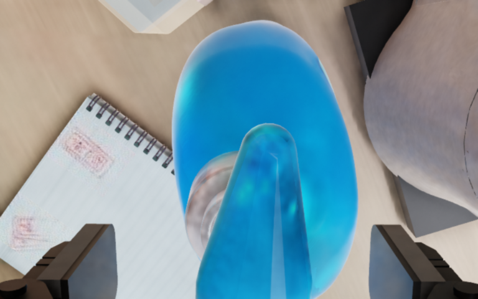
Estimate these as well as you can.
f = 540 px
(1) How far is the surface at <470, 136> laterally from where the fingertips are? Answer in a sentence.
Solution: The lateral shift required before the jaws line up with the surface at <470, 136> is 4 in to the right.
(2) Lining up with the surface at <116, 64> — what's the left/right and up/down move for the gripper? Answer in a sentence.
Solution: To center the surface at <116, 64> on the tool axis, the gripper moves 4 in to the left and 2 in up.
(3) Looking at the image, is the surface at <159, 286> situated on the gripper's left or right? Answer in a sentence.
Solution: To reach the surface at <159, 286>, the hand has to go left.
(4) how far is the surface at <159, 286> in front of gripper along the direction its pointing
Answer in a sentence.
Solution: Looking down the gripper's axis, the fingertips are behind the surface at <159, 286> by 10 in.
